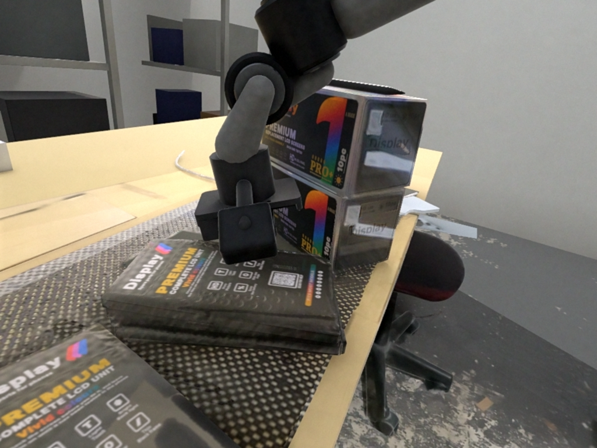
A straight line from the surface at (298, 315) to the surface at (133, 385) would be 12.5 centimeters long.
The surface at (372, 216) lies at roughly 39.3 centimeters from the camera.
In this image, the depth of the surface at (298, 315) is roughly 25.7 centimeters.
From the viewpoint of this photo, the surface at (51, 402) is 21.8 centimeters away.
Measured from the camera, the surface at (197, 353) is 28.0 centimeters away.
